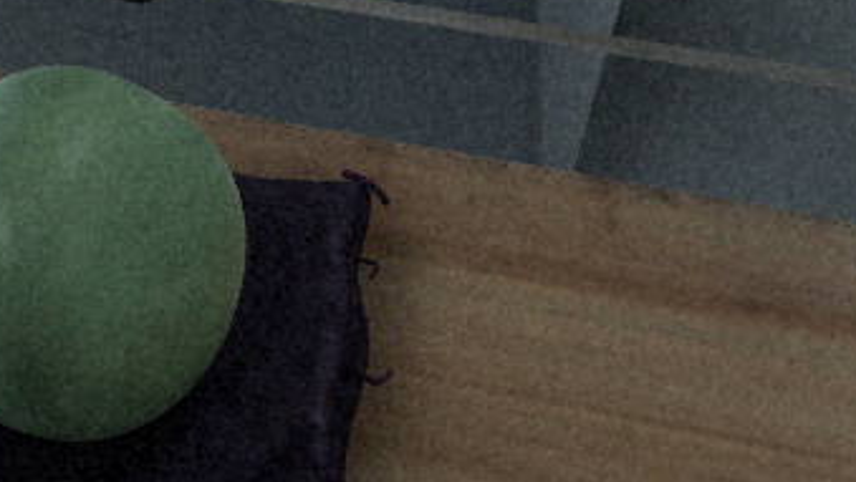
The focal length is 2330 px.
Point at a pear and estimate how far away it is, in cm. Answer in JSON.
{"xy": [8, 246], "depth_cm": 23.4}
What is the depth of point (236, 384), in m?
0.27
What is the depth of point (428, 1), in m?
0.59
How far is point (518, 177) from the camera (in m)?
0.30
